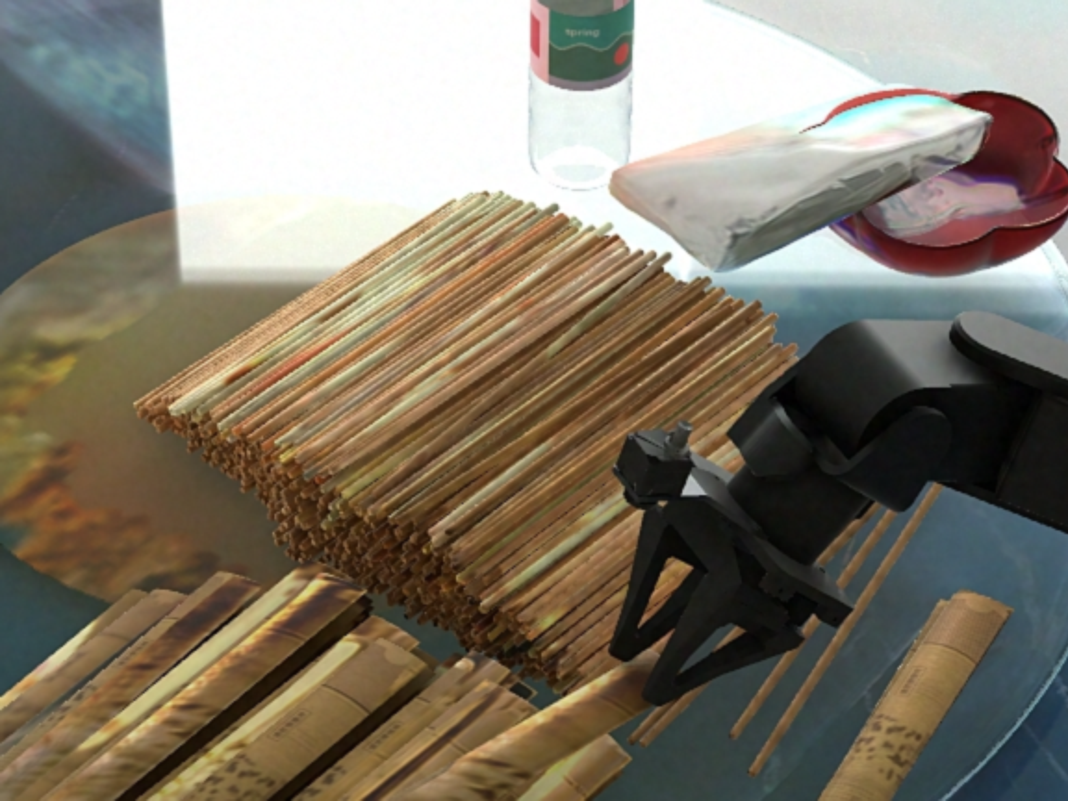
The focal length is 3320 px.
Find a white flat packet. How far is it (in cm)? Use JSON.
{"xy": [705, 210], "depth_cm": 205.3}
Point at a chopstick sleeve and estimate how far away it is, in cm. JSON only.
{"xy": [484, 772], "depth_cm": 156.7}
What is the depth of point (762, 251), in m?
2.02
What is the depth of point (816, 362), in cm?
158.3
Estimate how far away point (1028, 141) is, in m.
2.16
